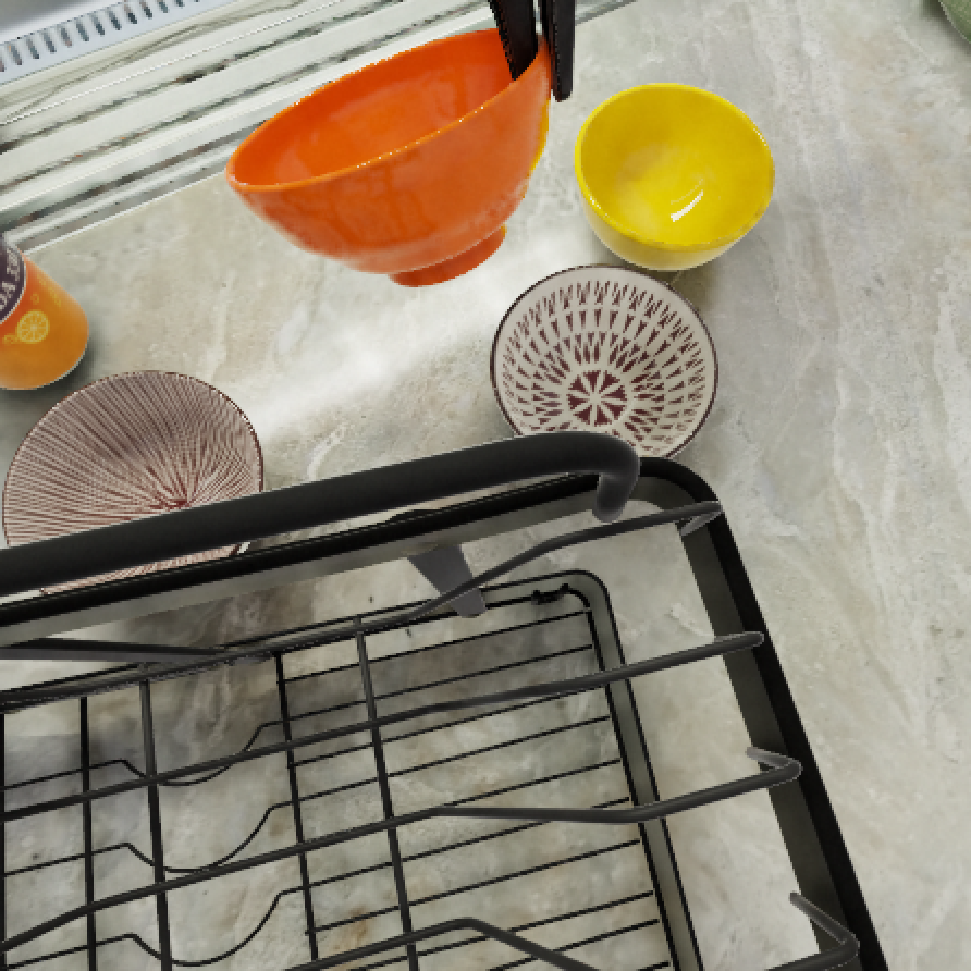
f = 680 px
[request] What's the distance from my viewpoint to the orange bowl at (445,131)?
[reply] 18.5 cm
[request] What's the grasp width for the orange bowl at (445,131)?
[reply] 9.4 cm
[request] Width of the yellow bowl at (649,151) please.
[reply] 11.4 cm
